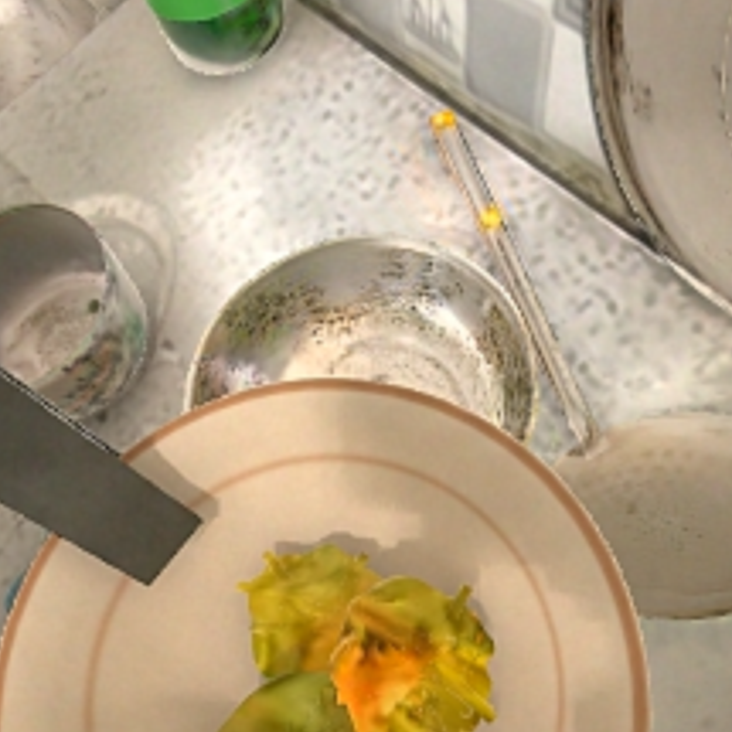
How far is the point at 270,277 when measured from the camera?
0.42 meters

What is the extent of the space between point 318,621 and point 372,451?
55 mm

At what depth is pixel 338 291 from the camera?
0.44 metres

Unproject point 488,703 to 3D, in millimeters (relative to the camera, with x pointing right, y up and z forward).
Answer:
(37, -101, 146)

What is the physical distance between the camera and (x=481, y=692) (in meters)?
0.14

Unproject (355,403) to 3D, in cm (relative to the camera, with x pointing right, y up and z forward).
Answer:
(-0.2, -1.5, 16.4)

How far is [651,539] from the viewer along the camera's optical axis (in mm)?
313

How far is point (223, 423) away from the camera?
169 millimetres

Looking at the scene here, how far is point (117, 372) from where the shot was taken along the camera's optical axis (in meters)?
0.45

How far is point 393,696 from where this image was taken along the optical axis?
13.4 cm

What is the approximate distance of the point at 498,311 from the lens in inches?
14.79

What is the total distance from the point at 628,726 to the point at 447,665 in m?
0.05

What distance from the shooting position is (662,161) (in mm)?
394

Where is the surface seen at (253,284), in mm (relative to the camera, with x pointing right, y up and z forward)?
(-73, 40, 415)
